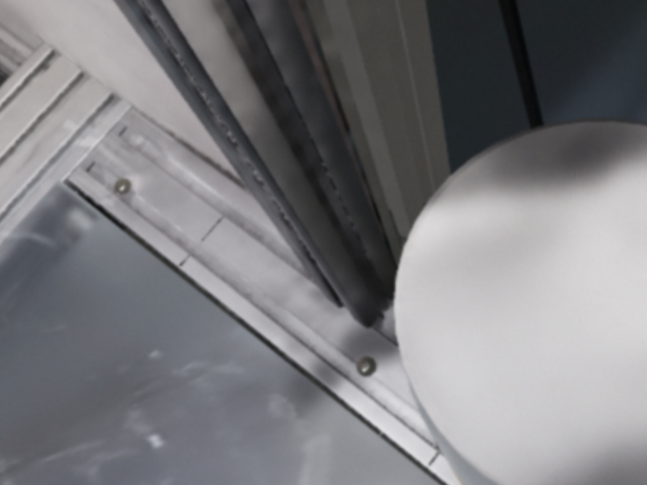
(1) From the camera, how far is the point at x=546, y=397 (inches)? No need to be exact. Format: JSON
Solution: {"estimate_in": 9}
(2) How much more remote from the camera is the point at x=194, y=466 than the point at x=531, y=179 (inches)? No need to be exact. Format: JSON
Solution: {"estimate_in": 7}
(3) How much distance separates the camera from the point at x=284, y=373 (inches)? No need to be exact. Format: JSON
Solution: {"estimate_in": 17}
